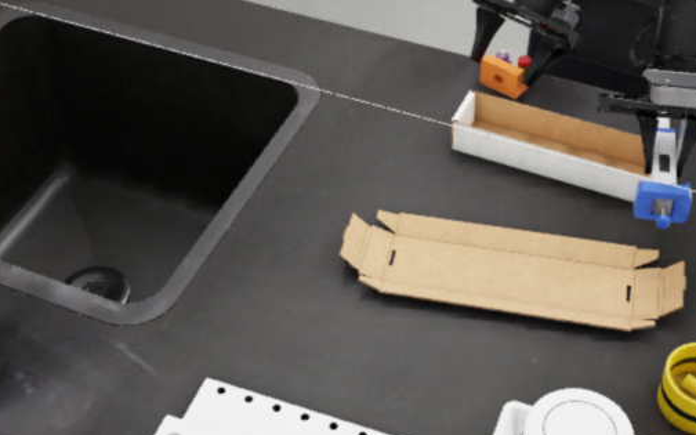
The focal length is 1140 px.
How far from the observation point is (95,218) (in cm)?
187.2

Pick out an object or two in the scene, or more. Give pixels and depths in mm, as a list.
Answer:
- holder [511,80]: 1545 mm
- brown cardboard [521,256]: 1361 mm

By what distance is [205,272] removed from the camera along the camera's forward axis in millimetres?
1360

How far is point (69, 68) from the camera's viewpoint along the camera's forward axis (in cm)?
178.5

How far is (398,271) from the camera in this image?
135.0 centimetres

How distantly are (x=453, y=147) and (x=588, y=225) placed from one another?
210 millimetres

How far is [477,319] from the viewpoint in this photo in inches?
51.20

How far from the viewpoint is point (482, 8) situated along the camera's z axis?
1.55m

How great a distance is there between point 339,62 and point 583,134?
1.224ft

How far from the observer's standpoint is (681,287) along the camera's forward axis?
50.48 inches

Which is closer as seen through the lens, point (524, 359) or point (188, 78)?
point (524, 359)

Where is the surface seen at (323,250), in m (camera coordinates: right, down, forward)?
(-0.029, 0.040, 1.380)

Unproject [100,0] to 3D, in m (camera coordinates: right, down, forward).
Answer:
(-0.382, -0.334, 1.755)

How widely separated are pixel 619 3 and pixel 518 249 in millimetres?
522

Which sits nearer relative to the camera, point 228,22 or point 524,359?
point 524,359

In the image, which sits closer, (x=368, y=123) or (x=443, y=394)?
(x=443, y=394)

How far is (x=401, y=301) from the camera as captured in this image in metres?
1.32

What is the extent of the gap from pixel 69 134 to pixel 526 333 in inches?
37.18
